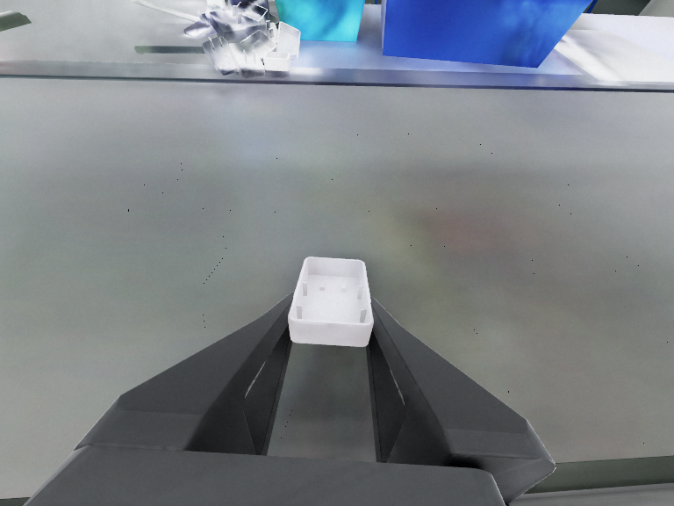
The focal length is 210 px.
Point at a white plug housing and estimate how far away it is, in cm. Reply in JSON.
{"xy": [333, 295], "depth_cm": 12.5}
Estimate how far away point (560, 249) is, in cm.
18.1
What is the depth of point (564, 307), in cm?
15.5
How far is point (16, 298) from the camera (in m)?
0.14
